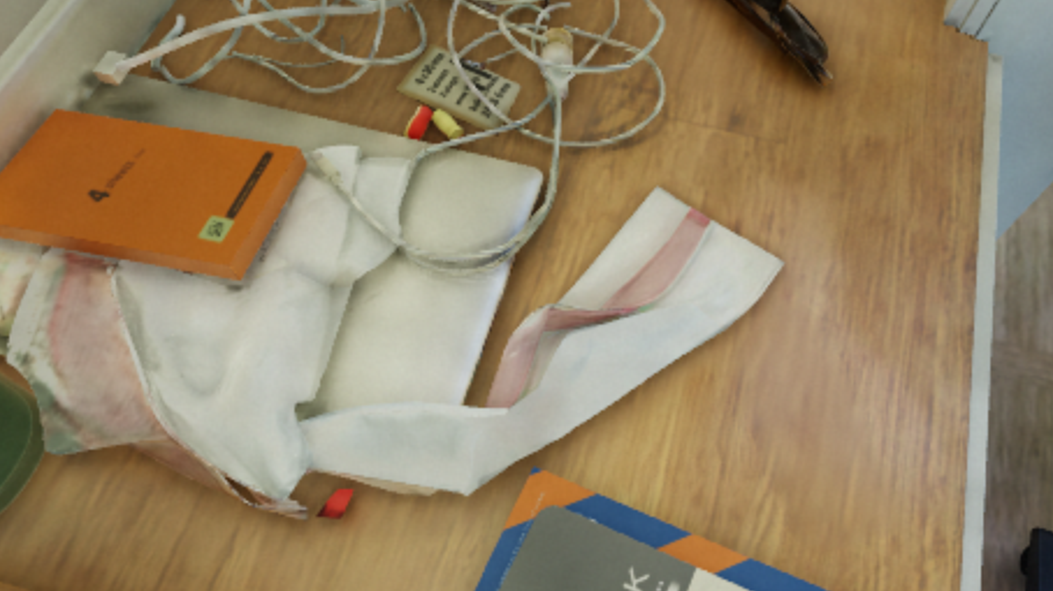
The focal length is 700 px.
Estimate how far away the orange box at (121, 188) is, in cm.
42.5
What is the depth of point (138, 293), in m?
0.400
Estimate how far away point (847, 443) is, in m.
0.408
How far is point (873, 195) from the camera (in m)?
0.480
